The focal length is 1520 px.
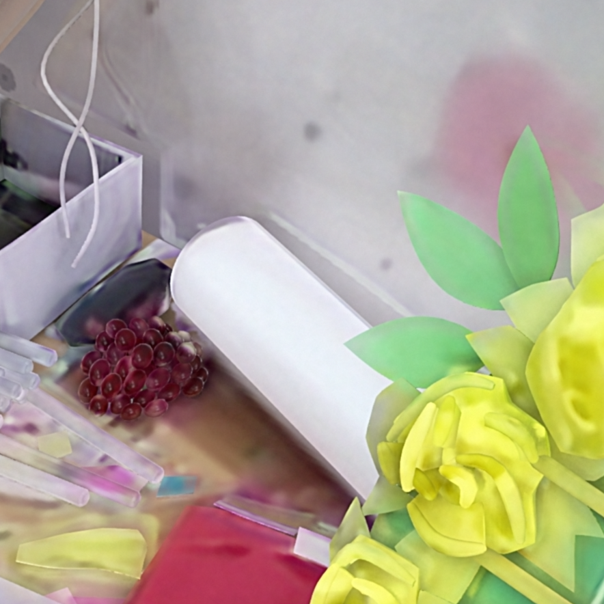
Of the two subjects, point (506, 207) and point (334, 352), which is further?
point (334, 352)

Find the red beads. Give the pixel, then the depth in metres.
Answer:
[167,361], 0.631 metres

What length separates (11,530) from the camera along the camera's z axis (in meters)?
0.567

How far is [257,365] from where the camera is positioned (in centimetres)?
60.2

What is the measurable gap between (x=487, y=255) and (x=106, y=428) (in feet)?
0.755

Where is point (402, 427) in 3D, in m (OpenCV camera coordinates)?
(0.029, 0.036, 0.431)

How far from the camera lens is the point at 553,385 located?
38.5 cm

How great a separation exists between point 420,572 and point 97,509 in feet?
0.576

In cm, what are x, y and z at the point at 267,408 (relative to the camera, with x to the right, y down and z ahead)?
(-1.4, 4.4, 62.6)

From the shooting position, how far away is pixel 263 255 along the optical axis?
62.3 cm

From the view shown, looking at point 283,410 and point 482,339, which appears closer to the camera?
point 482,339

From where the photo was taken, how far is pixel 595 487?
16.27 inches

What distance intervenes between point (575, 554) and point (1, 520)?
242mm

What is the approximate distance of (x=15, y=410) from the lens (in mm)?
619

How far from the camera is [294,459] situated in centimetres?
60.3

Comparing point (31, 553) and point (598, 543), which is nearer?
point (598, 543)

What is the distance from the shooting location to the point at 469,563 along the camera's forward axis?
1.421 ft

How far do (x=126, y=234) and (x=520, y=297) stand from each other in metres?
0.292
